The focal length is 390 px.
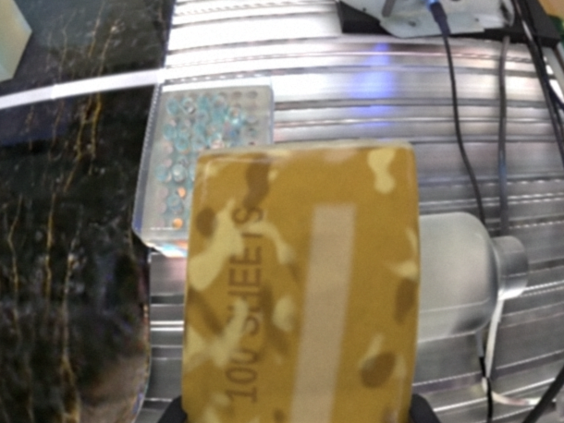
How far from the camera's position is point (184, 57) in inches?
13.94

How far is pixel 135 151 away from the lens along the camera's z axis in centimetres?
31.7

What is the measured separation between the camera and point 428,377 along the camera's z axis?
0.814ft

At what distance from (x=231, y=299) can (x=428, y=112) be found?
0.271 m

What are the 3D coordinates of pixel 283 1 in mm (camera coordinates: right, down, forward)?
(0, -227, 378)

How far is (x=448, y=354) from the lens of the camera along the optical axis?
0.253 meters

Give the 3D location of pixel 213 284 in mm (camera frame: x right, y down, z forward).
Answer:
(-24, 26, 133)

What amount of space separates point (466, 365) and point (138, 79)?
1.242 ft

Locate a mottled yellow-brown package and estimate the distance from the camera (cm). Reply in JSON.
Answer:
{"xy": [279, 247], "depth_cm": 13.5}

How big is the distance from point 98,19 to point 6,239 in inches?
10.54

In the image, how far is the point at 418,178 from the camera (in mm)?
302

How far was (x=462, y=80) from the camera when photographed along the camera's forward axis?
33.5 centimetres

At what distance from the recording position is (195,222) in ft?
0.471

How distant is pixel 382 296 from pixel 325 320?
21 mm

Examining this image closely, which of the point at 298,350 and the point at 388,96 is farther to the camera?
the point at 388,96

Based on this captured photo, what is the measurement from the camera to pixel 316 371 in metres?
0.121

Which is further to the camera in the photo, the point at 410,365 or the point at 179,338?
the point at 179,338

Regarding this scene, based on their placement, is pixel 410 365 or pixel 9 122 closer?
pixel 410 365
